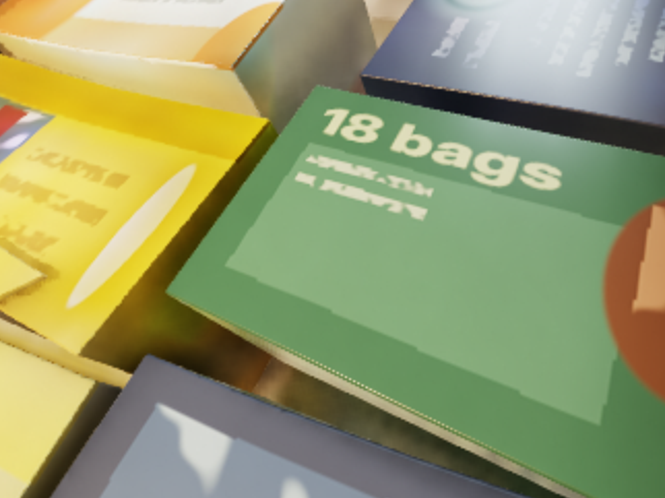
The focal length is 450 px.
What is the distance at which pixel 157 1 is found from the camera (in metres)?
0.153

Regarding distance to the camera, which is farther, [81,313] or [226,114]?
[226,114]

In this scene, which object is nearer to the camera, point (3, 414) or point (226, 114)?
point (3, 414)

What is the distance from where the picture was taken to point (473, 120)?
0.107m

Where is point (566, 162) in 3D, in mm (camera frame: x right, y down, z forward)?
(55, -20, 94)

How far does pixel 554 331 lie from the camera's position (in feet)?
0.263

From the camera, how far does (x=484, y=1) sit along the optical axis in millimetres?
127

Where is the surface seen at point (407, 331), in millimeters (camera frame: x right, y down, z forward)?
(16, 15, 88)

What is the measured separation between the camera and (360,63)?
6.52 inches

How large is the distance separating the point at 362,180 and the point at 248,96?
4.4 centimetres

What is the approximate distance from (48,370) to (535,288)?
0.104 m

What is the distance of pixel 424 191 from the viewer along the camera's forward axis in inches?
4.00

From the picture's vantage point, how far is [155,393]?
0.108m

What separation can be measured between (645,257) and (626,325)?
1.5cm

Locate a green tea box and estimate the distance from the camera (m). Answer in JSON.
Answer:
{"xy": [488, 317], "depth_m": 0.085}

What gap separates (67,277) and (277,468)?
0.065 m

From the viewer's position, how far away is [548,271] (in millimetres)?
85
